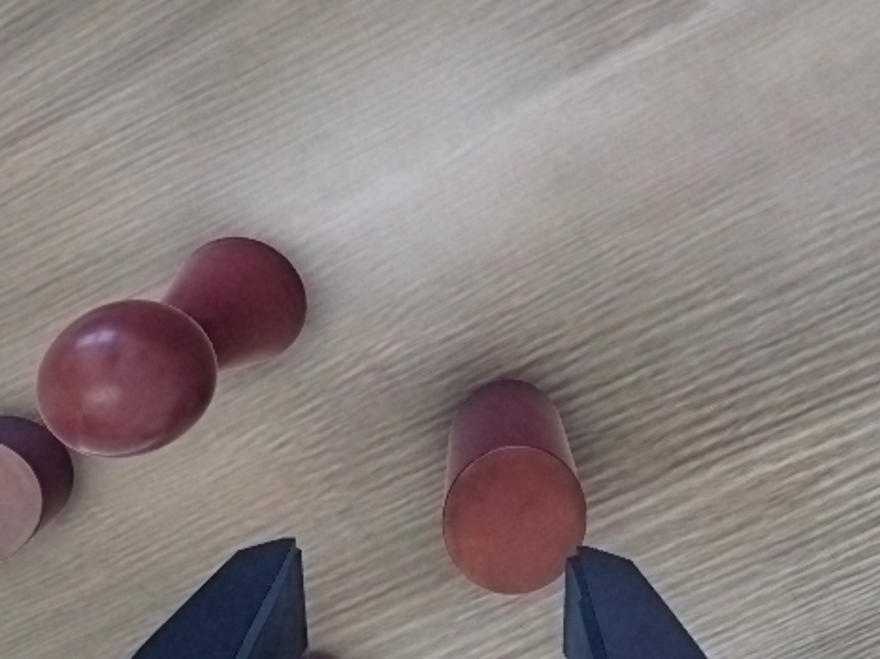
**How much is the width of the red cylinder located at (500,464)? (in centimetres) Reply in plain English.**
To grasp the red cylinder located at (500,464), the gripper must open about 3.3 cm.

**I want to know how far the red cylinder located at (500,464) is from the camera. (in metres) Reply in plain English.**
The red cylinder located at (500,464) has a depth from the camera of 0.142 m.

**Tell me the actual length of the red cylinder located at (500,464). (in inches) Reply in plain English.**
The maximum extent of the red cylinder located at (500,464) is roughly 2.2 in.

